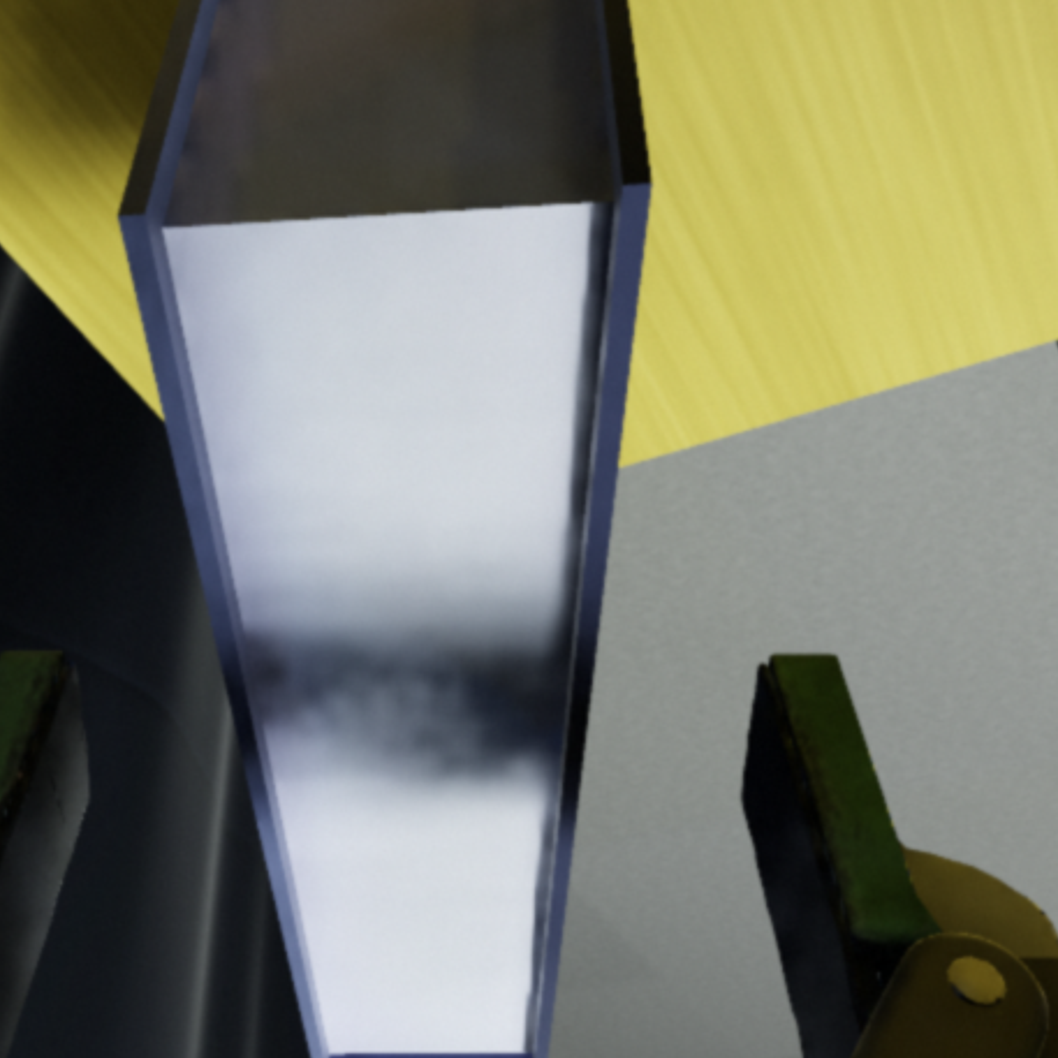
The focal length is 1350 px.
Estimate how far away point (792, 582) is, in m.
1.790
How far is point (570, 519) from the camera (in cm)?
11.7
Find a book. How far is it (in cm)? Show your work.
Pixel: (359, 332)
Opposite edges: (164, 417), (625, 417)
Size in pixels = 625 - 164 = 461 px
Physical size ≈ 3.5 cm
Depth = focal length × physical size / size in pixels = 1350 × 3.5 / 461 = 10.2 cm
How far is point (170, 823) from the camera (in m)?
1.195
